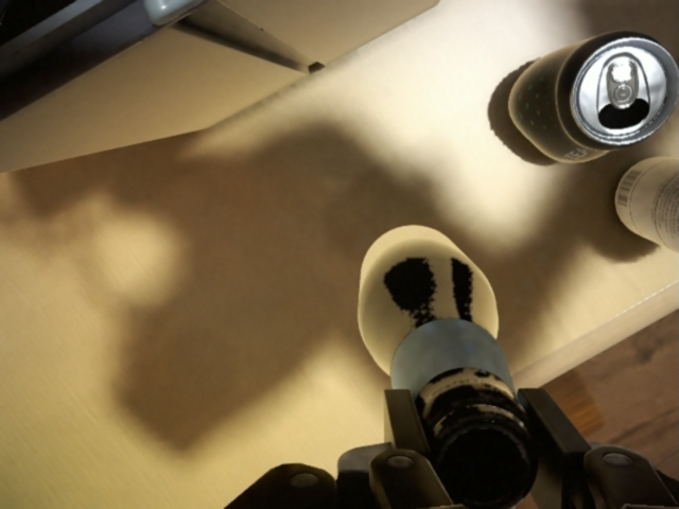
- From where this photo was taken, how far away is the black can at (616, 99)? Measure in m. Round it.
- Its depth is about 0.34 m.
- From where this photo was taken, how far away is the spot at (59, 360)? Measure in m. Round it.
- Its depth is about 0.52 m.
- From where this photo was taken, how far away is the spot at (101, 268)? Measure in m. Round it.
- Its depth is about 0.50 m.
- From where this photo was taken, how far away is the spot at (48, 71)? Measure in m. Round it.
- Its depth is about 0.12 m.
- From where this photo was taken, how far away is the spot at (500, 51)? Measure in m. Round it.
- Its depth is about 0.44 m.
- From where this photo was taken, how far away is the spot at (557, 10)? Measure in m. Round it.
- Its depth is about 0.44 m.
